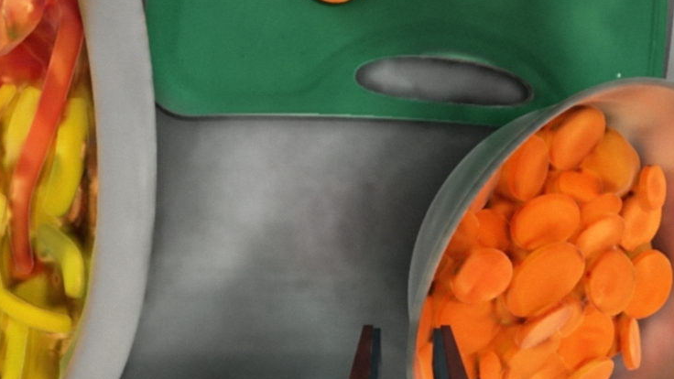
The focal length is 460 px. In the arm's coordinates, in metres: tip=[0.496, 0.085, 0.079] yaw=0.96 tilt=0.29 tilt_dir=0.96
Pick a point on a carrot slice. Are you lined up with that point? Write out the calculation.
Carrot slice: pixel (543, 271)
Spot straight below the gripper: (365, 276)
Gap right in the image ≈ 0.073 m
Gap up in the image ≈ 0.020 m
Image right, in the arm's axes = (cos(yaw), sin(yaw)) = (cos(0.96), sin(0.96)) = (0.574, 0.819)
Image up, in the arm's axes = (-sin(yaw), cos(yaw)) = (-0.819, 0.574)
Move = gap right · image right + gap up · image up = 0.073 · (0.574, 0.819) + 0.020 · (-0.819, 0.574) = (0.026, 0.071) m
New position = tip + move = (0.496, 0.085) + (0.026, 0.071) = (0.522, 0.156) m
Length of the move = √(0.026² + 0.071²) = 0.076 m
Lined up (within 0.02 m)? 0.076 ≥ 0.02, so no
